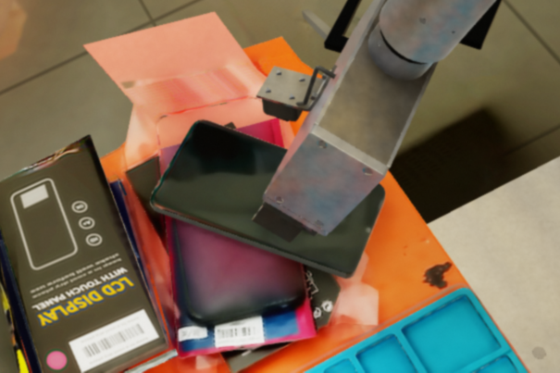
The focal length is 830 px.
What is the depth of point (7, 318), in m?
0.513
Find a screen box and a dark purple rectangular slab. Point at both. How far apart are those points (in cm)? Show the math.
Screen box: pixel (74, 271), depth ≈ 55.0 cm
Dark purple rectangular slab: pixel (235, 287), depth ≈ 57.9 cm
Offset across the image ≈ 10.8 cm
Depth offset = 57.9 − 55.0 = 2.9 cm
Total distance = √(offset across the image² + depth offset²) = √(10.8² + 2.9²) = 11.2 cm
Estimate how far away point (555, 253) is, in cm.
87.5
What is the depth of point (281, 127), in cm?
64.7
